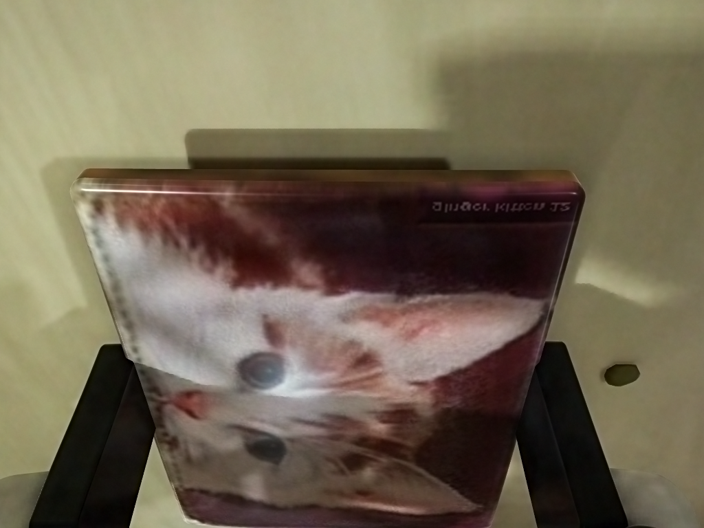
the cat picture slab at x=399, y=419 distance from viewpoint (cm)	12.3
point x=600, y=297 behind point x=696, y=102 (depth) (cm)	3.0
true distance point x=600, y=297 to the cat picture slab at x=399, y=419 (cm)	5.5
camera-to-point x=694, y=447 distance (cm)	18.0
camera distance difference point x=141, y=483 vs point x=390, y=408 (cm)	6.8
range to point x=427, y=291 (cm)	10.1
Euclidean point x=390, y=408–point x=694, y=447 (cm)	11.1
